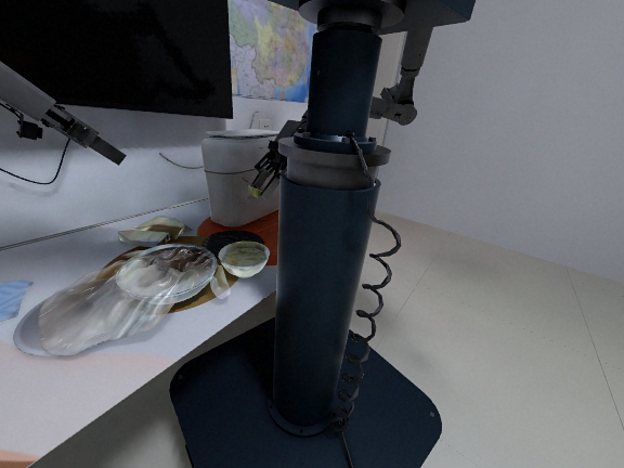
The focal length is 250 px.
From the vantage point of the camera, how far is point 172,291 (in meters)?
0.438

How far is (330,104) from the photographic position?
1.029ft

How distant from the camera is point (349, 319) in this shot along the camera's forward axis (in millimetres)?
470

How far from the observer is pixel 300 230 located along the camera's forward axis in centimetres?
36.2

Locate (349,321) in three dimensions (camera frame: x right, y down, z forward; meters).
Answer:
(0.068, 0.163, 0.476)

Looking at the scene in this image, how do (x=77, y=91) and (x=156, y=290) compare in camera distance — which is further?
(x=77, y=91)

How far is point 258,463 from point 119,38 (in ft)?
3.406

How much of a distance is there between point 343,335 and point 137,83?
83.6cm

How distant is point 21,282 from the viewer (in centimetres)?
49.6

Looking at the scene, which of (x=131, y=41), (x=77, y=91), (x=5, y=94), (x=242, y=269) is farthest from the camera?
(x=131, y=41)

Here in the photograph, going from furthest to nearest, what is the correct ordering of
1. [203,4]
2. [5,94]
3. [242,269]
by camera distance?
1. [203,4]
2. [242,269]
3. [5,94]

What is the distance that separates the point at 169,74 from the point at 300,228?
0.725 metres

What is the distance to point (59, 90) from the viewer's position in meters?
0.566

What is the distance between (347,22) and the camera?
11.04 inches

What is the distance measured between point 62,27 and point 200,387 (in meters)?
0.892

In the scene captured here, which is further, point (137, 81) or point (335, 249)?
point (137, 81)

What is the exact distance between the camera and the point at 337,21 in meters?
0.282

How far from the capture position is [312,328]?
1.430 feet

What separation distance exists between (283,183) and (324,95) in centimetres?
12.4

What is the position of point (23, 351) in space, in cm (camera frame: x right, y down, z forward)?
(-43.7, 17.8, 36.8)

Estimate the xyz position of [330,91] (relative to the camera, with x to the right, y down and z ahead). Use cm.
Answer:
(2.2, -17.2, 30.8)

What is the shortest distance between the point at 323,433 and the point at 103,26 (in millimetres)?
1087

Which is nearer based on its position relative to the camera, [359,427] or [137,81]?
[359,427]
